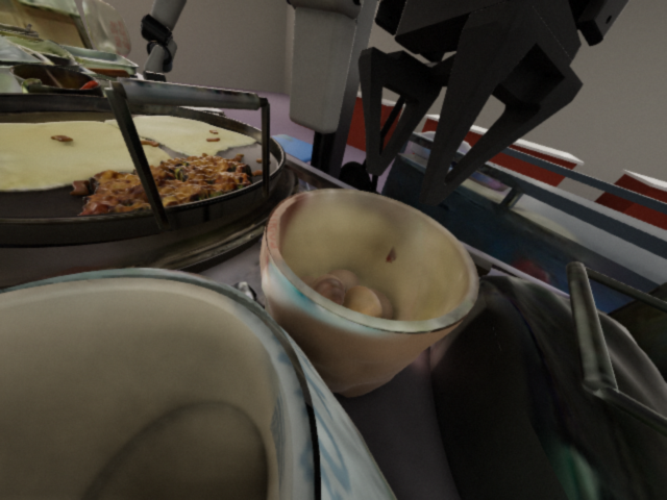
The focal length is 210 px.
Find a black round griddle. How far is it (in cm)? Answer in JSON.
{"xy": [24, 208], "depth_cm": 25.6}
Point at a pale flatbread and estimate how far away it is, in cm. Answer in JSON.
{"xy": [152, 129], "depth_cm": 50.1}
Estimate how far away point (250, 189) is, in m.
0.34
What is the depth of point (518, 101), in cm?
10.2
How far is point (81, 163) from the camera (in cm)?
34.3
